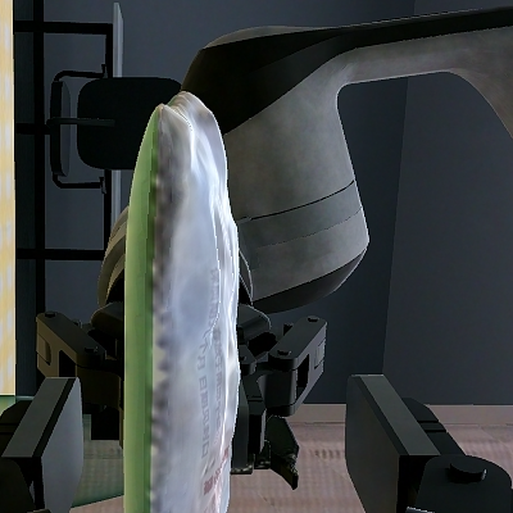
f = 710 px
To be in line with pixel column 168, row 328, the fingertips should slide 1.0 cm to the left.
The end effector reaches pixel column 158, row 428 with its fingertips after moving 1.3 cm to the left, 1.2 cm down and 2.2 cm forward.
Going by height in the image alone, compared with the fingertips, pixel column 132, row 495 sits lower.
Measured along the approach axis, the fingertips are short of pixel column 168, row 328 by 2.3 cm.
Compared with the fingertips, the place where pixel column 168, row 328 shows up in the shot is higher.
